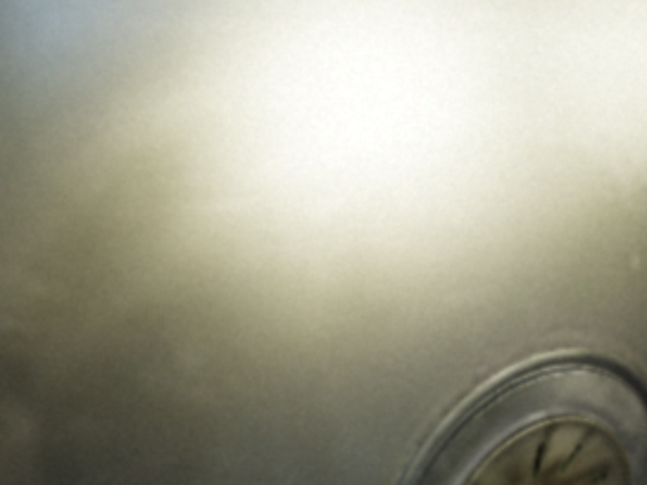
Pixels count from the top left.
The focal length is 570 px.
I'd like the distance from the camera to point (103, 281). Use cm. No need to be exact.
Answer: about 13 centimetres
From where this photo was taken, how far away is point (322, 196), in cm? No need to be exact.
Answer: about 14 centimetres
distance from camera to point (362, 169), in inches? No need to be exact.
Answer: about 6 inches
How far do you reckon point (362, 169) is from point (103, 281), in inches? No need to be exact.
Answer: about 3 inches
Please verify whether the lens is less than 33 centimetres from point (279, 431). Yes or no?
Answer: yes
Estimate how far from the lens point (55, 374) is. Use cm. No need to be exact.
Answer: about 13 centimetres
